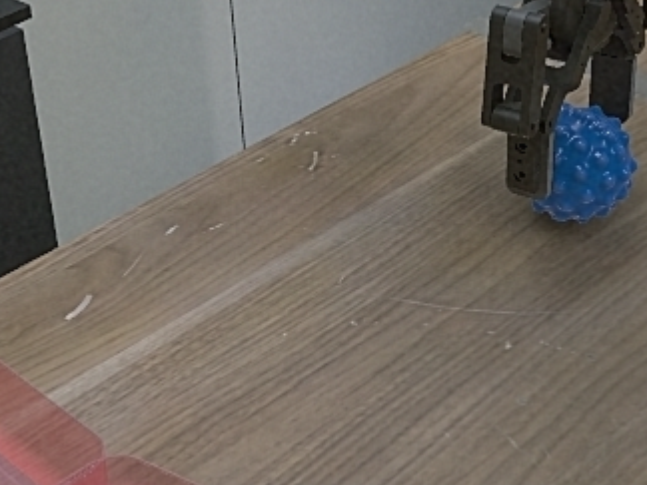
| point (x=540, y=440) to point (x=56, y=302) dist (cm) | 25.2 |
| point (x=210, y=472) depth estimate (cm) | 66.0 |
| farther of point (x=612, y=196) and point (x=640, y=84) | point (x=640, y=84) |
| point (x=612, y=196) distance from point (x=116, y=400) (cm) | 26.8 |
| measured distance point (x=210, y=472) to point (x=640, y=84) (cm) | 40.5 |
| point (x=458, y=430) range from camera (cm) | 67.7 |
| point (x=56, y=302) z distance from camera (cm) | 76.7 |
